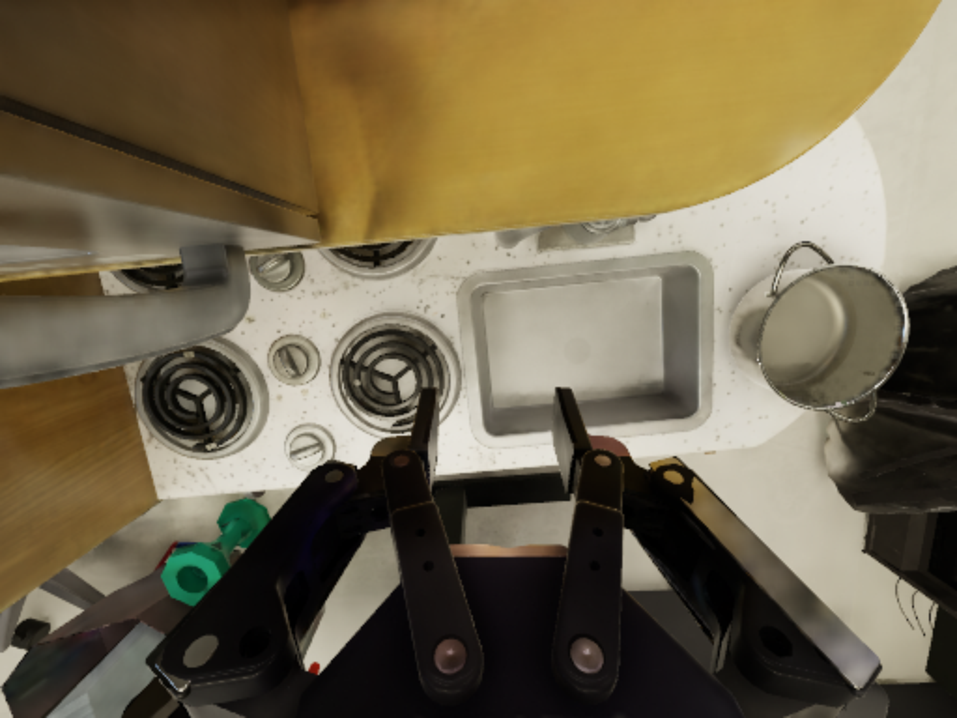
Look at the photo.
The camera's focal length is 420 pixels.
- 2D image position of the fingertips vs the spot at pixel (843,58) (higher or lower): lower
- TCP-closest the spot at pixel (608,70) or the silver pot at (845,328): spot at pixel (608,70)
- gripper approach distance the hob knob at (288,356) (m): 0.223
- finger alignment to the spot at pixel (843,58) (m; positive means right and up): 0.132, 0.122
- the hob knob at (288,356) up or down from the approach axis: down
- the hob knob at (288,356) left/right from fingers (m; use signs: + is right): -0.194
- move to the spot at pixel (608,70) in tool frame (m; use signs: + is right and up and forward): 0.043, 0.118, 0.055
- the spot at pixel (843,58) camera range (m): 0.162
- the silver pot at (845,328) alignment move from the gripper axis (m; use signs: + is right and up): 0.358, -0.079
